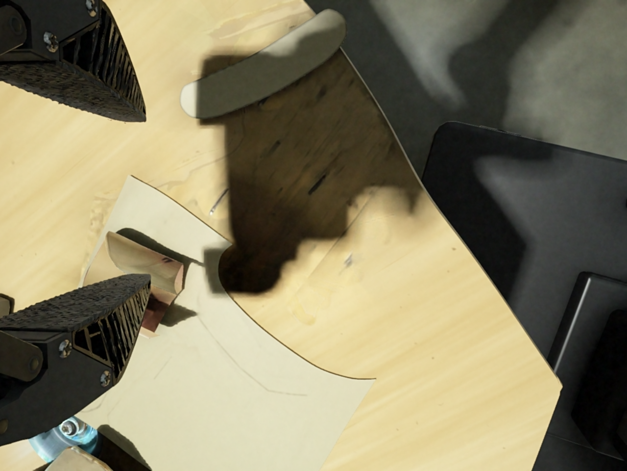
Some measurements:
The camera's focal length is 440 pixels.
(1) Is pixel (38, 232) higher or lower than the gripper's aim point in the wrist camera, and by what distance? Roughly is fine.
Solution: down: 2 cm
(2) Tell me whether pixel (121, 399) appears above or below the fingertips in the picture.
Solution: below
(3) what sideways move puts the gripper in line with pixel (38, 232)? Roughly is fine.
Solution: left: 10 cm
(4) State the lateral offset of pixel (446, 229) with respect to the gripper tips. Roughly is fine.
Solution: right: 14 cm
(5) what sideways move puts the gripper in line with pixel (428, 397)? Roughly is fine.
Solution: right: 13 cm
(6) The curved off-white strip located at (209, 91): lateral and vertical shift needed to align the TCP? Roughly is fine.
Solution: right: 2 cm, up: 6 cm
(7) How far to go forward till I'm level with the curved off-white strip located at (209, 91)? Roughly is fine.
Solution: 4 cm
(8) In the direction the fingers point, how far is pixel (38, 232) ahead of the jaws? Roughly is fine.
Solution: 6 cm
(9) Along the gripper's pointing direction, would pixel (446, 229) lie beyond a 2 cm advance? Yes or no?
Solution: yes
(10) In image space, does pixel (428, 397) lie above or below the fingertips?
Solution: below
